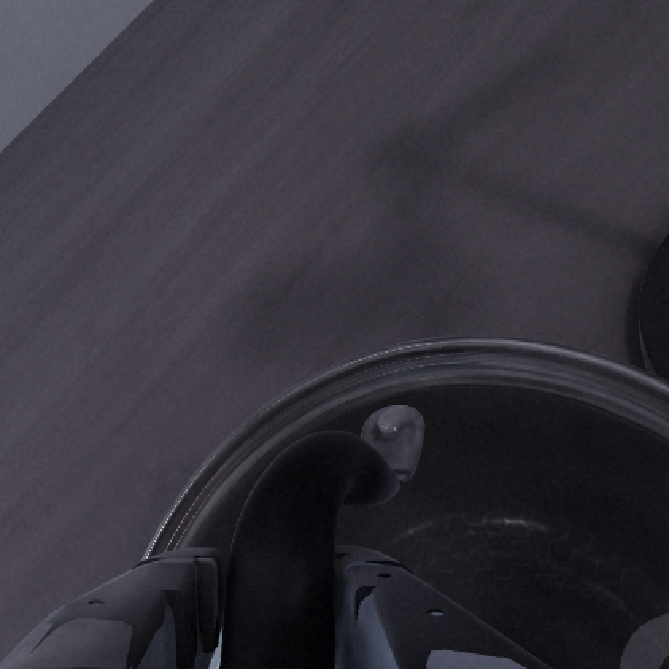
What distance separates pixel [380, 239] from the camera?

12.4 inches.

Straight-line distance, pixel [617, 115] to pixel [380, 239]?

4.4 inches.

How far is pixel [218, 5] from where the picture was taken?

19.3 inches.

